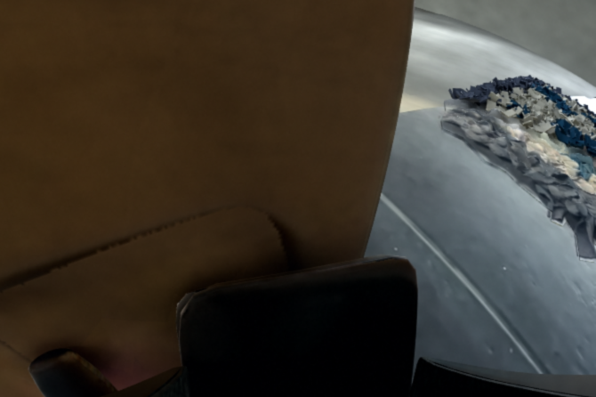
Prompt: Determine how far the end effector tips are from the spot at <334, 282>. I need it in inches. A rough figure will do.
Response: 1 inch

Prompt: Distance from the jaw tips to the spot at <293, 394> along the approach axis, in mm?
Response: 7 millimetres

